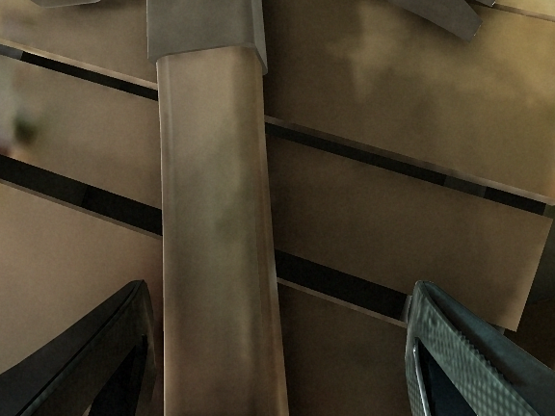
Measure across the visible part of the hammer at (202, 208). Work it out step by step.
Actual size ≈ 3.0 cm
Endpoints: (162, 210), (270, 205)
Apparent size = √((270 − 162)² + (210 − 205)²) = 108 px
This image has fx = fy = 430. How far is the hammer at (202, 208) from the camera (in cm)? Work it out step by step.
Distance = focal length × actual size / apparent size = 430 × 3.0 / 108 = 11.9 cm
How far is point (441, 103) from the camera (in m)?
0.13
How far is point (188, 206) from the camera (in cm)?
11.5
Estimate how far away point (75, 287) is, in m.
0.15
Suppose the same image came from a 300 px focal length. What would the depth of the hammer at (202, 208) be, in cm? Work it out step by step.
Distance = focal length × actual size / apparent size = 300 × 3.0 / 108 = 8.3 cm
